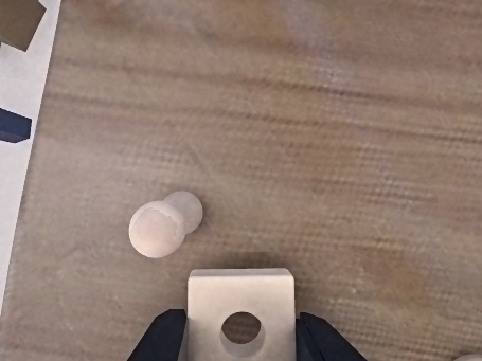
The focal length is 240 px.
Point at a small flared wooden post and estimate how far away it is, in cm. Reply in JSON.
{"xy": [170, 222], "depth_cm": 7.9}
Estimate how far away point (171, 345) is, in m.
0.078
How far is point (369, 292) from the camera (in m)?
0.134
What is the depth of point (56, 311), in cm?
13.3
